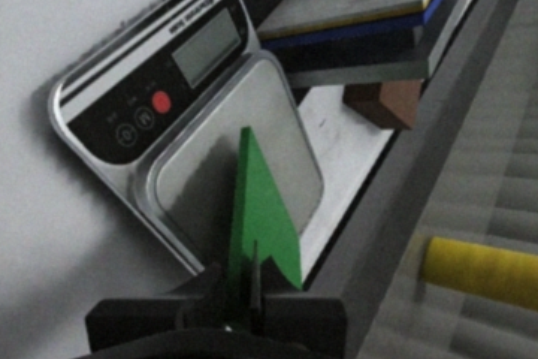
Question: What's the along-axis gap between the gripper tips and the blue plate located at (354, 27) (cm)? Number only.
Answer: 10.0

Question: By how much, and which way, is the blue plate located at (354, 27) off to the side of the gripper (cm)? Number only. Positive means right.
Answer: +6.5

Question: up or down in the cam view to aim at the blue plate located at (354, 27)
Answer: up

